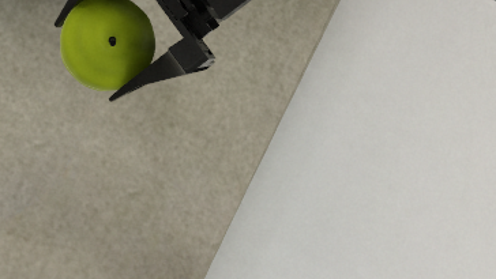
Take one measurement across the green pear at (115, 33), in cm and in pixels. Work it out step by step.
True span ≈ 6.9 cm
Endpoints: (68, 70), (144, 11)
Span in the image = √((144 − 68)² + (70 − 11)²) = 96 px
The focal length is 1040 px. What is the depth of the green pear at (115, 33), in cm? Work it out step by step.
Depth = focal length × true span / span in the image = 1040 × 6.9 / 96 = 74.8 cm
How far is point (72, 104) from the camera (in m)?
0.885
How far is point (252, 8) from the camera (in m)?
0.917
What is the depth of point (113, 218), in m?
0.879
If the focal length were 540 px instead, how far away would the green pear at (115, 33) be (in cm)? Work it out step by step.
Depth = focal length × true span / span in the image = 540 × 6.9 / 96 = 38.8 cm
